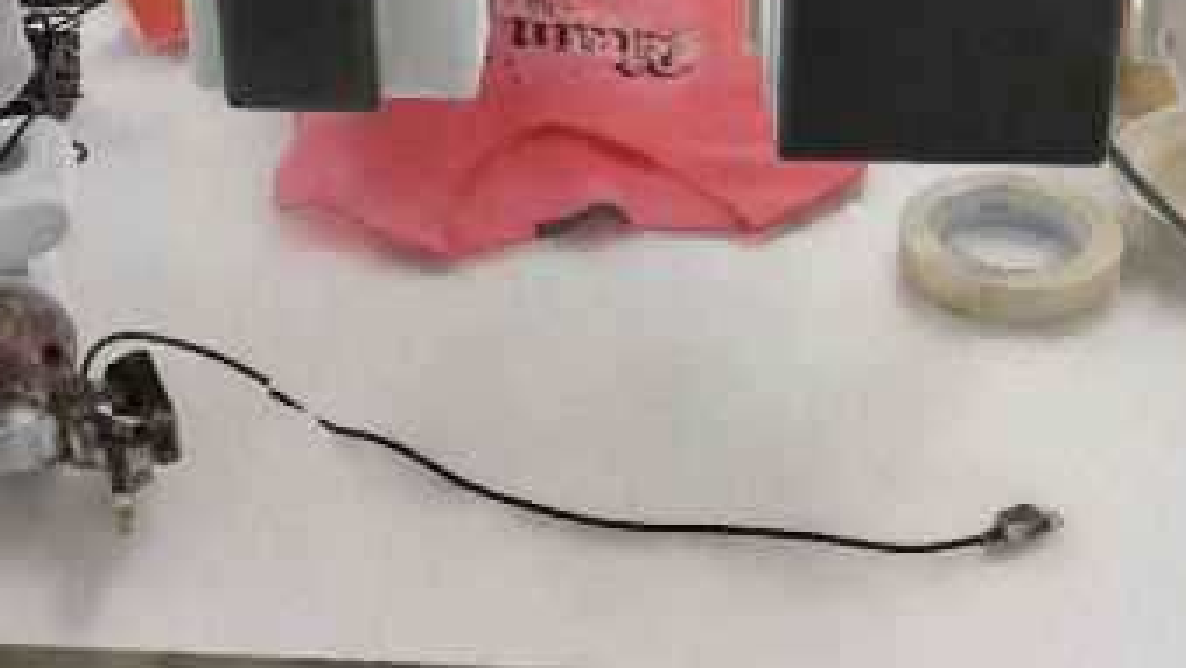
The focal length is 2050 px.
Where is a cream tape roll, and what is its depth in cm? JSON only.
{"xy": [1023, 194], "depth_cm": 112.1}
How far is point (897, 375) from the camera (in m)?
1.016
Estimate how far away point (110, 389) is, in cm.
95.3
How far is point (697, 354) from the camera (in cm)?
103.6
